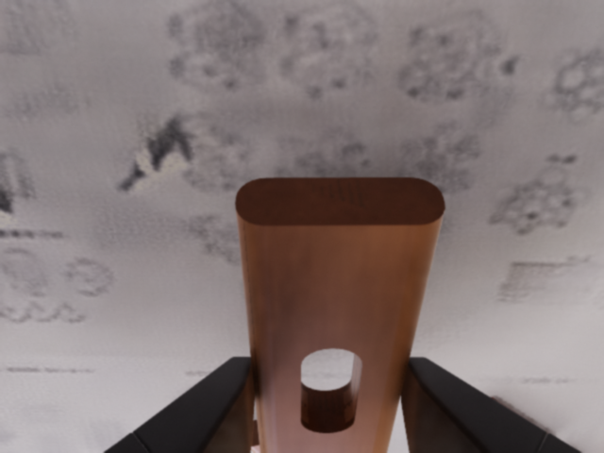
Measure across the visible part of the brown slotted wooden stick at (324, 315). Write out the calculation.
Physical span ≈ 2.8 cm
Endpoints: (246, 315), (419, 315)
Span in pixels = 419 − 246 = 173 px
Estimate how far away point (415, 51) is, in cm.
10.6
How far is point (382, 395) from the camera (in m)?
0.11
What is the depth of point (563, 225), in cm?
13.8
